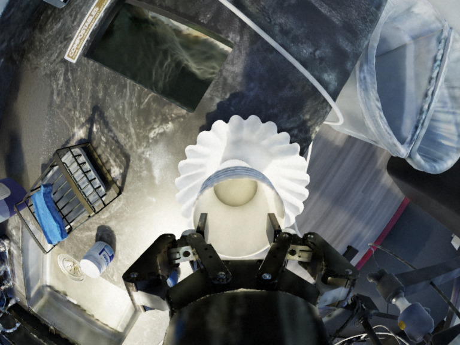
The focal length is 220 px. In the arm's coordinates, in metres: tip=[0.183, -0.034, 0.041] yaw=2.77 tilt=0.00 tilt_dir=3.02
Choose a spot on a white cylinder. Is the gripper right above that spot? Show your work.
White cylinder: pixel (93, 272)
Going straight down, the gripper lands at: (235, 189)
Error right in the picture ≈ -0.255 m
Error up in the picture ≈ -0.160 m
Picture right, in the arm's axes = (cos(yaw), sin(yaw)) = (cos(2.77), sin(2.77)) = (-0.932, 0.363)
Picture up, in the arm's axes = (-sin(yaw), cos(yaw)) = (-0.363, -0.932)
Move = error right × picture right + error up × picture up = -0.255 × (-0.932, 0.363) + (-0.160) × (-0.363, -0.932) = (0.296, 0.057) m
Target = tip + move = (0.183, -0.034) + (0.296, 0.057) = (0.479, 0.023) m
Distance to move = √(0.296² + 0.057²) = 0.301 m
Lined up (within 0.02 m)? 0.301 ≥ 0.02, so no
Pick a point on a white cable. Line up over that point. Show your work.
White cable: pixel (280, 48)
Going straight down, the gripper lands at: (235, 189)
Error right in the picture ≈ 0.063 m
Error up in the picture ≈ 0.197 m
Picture right, in the arm's axes = (cos(yaw), sin(yaw)) = (cos(2.77), sin(2.77)) = (-0.932, 0.363)
Picture up, in the arm's axes = (-sin(yaw), cos(yaw)) = (-0.363, -0.932)
Move = error right × picture right + error up × picture up = 0.063 × (-0.932, 0.363) + 0.197 × (-0.363, -0.932) = (-0.130, -0.161) m
Target = tip + move = (0.183, -0.034) + (-0.130, -0.161) = (0.053, -0.195) m
Distance to move = √((-0.130)² + (-0.161)²) = 0.207 m
Lined up already (within 0.02 m)? 0.207 ≥ 0.02, so no
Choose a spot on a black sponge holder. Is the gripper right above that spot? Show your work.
Black sponge holder: pixel (57, 160)
Going straight down, the gripper lands at: (235, 189)
Error right in the picture ≈ -0.248 m
Error up in the picture ≈ 0.053 m
Picture right, in the arm's axes = (cos(yaw), sin(yaw)) = (cos(2.77), sin(2.77)) = (-0.932, 0.363)
Picture up, in the arm's axes = (-sin(yaw), cos(yaw)) = (-0.363, -0.932)
Move = error right × picture right + error up × picture up = -0.248 × (-0.932, 0.363) + 0.053 × (-0.363, -0.932) = (0.212, -0.139) m
Target = tip + move = (0.183, -0.034) + (0.212, -0.139) = (0.395, -0.173) m
Distance to move = √(0.212² + (-0.139)²) = 0.254 m
Lined up (within 0.02 m)? 0.254 ≥ 0.02, so no
